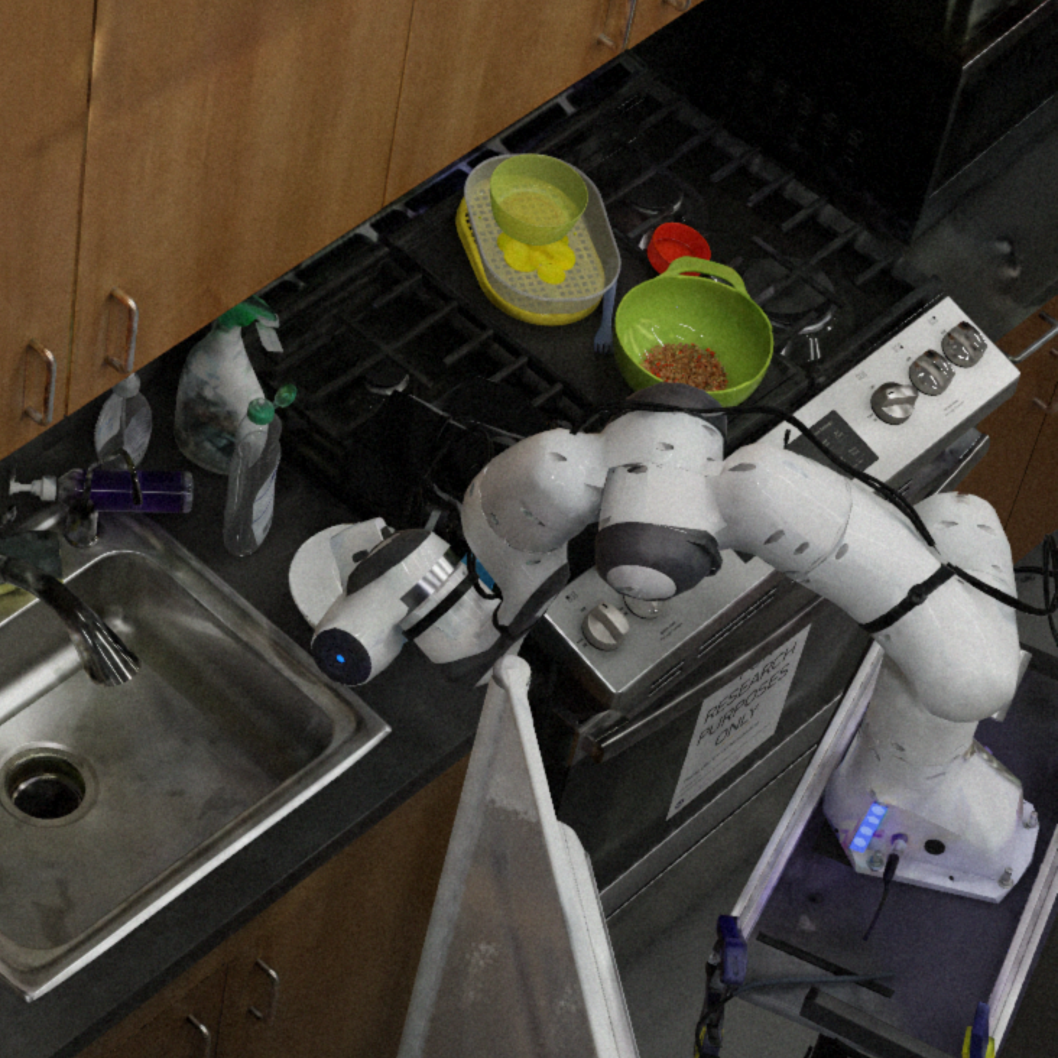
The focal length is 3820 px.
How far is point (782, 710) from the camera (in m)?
4.851
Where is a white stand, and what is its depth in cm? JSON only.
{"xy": [526, 987], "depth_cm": 359.5}
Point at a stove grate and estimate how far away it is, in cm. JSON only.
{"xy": [880, 257], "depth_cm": 466.2}
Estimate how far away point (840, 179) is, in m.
4.799
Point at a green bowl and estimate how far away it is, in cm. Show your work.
Position in the image: (695, 314)
Edge pixels: (615, 315), (773, 343)
Span in pixels = sqrt((773 - 615)^2 + (343 - 315)^2) = 160 px
True span: about 18.5 cm
Distance = focal length * true span / span in pixels = 3820 * 18.5 / 160 = 441.7 cm
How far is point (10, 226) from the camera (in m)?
3.505
